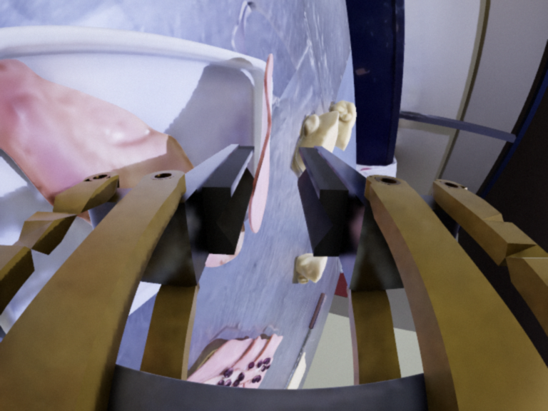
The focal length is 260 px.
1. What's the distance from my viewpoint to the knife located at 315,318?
28.4in.
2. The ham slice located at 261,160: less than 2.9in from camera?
No.
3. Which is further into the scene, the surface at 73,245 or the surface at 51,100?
The surface at 73,245.
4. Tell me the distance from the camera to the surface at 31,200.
2.6in.
